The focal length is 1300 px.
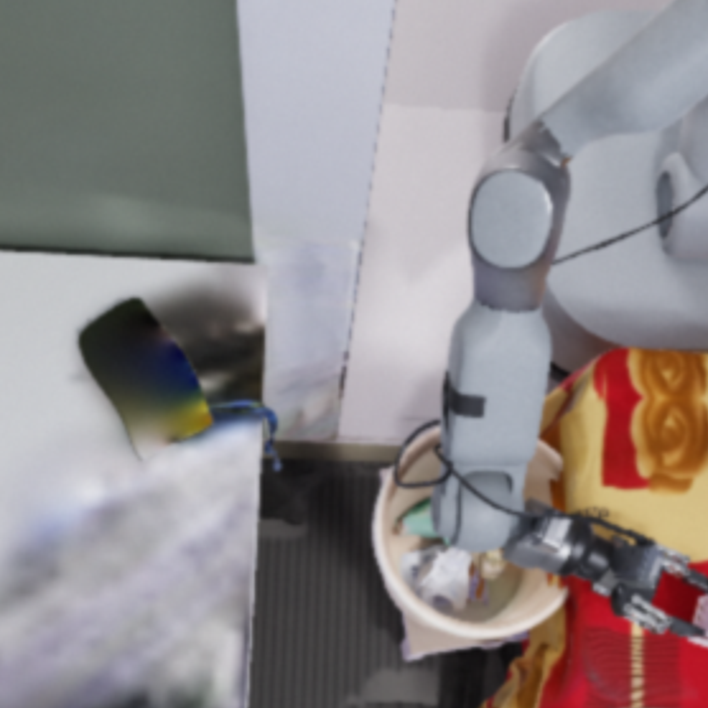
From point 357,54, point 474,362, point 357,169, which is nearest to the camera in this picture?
point 357,54

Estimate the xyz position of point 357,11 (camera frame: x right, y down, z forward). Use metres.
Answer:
(0.004, -0.245, 0.945)

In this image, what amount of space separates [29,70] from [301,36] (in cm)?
22.5

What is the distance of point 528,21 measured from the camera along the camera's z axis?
2.375 m

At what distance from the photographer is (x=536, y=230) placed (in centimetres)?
122.8

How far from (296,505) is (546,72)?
0.787 meters

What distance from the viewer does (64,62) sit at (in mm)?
1031

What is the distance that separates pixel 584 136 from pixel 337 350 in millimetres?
532

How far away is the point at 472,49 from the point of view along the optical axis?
235.0 cm

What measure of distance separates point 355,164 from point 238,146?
0.105 m

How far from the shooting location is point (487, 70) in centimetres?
233.9

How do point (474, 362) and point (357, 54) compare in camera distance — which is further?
point (474, 362)

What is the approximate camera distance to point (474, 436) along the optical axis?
1345 mm

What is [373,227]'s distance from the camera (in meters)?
2.230

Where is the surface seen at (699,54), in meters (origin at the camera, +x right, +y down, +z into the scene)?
(0.306, -0.264, 1.150)

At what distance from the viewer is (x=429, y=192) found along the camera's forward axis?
225.7 centimetres

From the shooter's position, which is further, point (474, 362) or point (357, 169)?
point (474, 362)
